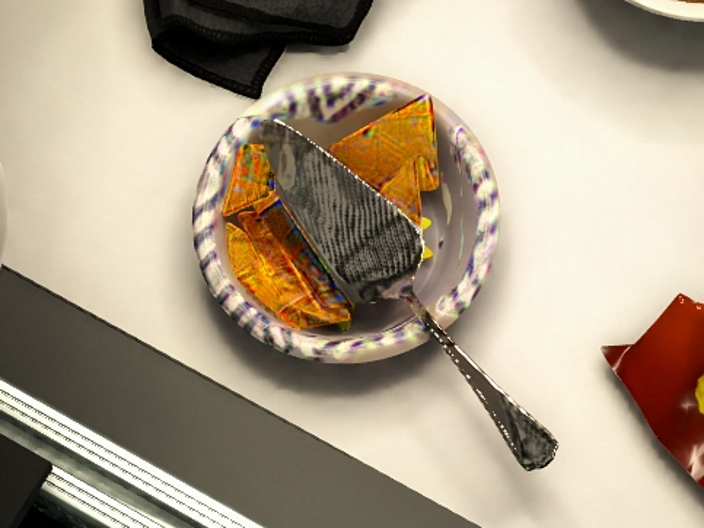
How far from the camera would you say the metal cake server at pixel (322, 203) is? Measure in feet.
4.7 feet.
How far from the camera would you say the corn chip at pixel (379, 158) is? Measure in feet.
4.8 feet.
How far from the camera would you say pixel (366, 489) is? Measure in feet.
4.3 feet.
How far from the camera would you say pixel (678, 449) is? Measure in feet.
4.6 feet.
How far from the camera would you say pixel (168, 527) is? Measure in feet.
4.3 feet.
